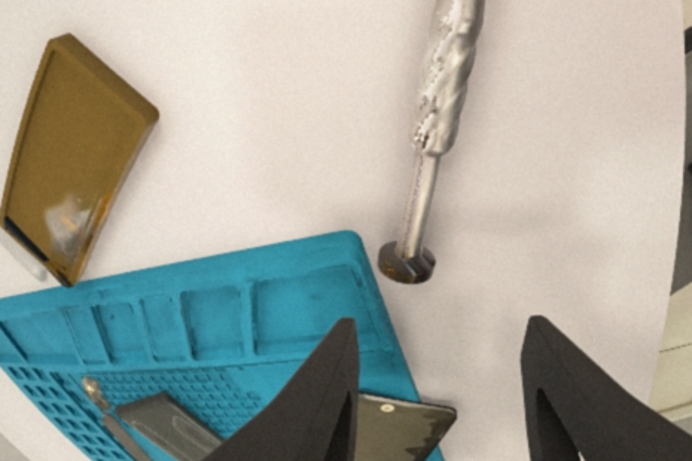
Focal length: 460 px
Prompt: How much further along its pointing direction must the tool tip go to reach the level of the brownish-gold container located at x=64, y=220 in millimeters? Format: JSON
Response: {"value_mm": 59}

Prompt: From the wrist camera view, how far is the silver screwdriver located at x=435, y=133 from the fingertips in millimeters? Format: JSON
Response: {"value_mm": 55}

Prompt: Report the distance the grey phone battery located at x=174, y=424 lies ahead of the fingertips along the gripper's heading. Give it in millimeters. Format: JSON
Response: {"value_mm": 56}

Prompt: Does the hand's line of travel pass the spot at x=338, y=287 at a distance of 20 millimeters or less? Format: JSON
Response: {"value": false}

Prompt: Estimate the straight-line distance from the gripper tips to the spot at x=6, y=197. Give it in millimeters. Format: JSON
Response: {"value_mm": 190}

